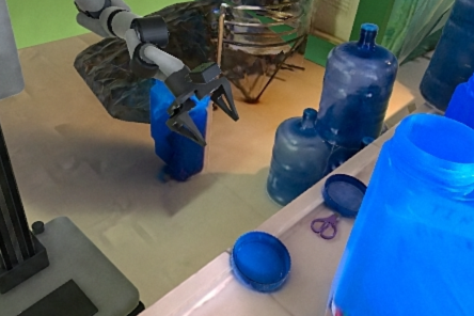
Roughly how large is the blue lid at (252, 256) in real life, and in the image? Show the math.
Real size ≈ 11.9 cm
Endpoints: (232, 246), (288, 274)
Apparent size = √((288 − 232)² + (274 − 246)²) = 63 px
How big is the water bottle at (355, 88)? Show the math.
Real size ≈ 42.4 cm
Endpoints: (341, 147), (368, 38)
Apparent size = √((368 − 341)² + (147 − 38)²) = 112 px
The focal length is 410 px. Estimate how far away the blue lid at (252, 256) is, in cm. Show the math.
Distance from the camera = focal length × real size ÷ apparent size = 410 × 11.9 ÷ 63 = 77.4 cm
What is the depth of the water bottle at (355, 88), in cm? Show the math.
Distance from the camera = focal length × real size ÷ apparent size = 410 × 42.4 ÷ 112 = 155.2 cm
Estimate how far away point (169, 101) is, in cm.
189.0
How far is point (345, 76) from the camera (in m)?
1.475
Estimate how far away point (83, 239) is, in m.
1.434
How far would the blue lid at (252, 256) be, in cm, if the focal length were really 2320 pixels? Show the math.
Distance from the camera = focal length × real size ÷ apparent size = 2320 × 11.9 ÷ 63 = 438.2 cm
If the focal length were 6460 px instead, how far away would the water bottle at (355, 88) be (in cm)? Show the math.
Distance from the camera = focal length × real size ÷ apparent size = 6460 × 42.4 ÷ 112 = 2445.6 cm
